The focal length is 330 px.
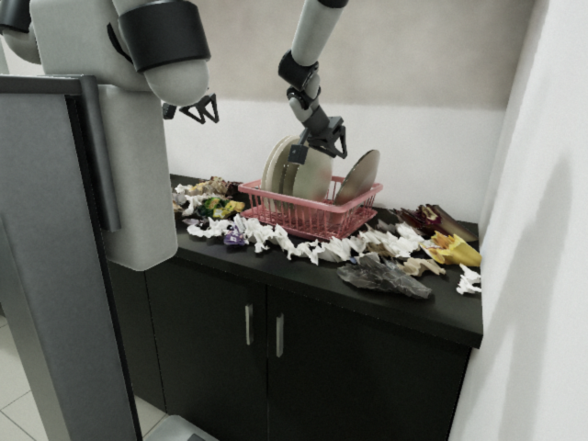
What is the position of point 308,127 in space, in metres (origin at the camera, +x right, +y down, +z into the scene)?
(0.032, -0.211, 0.744)

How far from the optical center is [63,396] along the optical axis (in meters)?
0.489

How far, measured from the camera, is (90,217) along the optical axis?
48.3cm

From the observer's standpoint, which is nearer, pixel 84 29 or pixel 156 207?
pixel 84 29

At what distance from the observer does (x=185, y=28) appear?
0.381 metres

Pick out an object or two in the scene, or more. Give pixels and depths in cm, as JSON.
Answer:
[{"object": "grey plastic bag", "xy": [378, 273], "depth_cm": 72.2}, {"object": "pink plastic dish rack", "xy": [324, 206], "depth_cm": 82.9}, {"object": "plate", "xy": [356, 180], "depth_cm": 84.9}, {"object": "large tissue", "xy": [210, 234], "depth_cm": 88.1}]

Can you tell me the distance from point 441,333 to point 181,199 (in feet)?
3.012

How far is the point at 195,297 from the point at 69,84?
65.1 cm

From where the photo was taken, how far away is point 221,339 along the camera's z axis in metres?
0.938

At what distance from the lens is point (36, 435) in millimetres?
1236

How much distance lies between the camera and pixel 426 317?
1.962 feet

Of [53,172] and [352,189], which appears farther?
[352,189]

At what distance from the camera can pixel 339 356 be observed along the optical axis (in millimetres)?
756

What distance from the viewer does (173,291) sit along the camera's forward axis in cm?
97.6

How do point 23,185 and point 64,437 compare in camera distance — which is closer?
point 23,185

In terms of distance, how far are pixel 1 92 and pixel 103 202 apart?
0.173 m

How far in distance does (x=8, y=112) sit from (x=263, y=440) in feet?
3.375

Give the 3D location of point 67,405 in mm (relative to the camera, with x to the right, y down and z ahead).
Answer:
(-342, 279, 497)
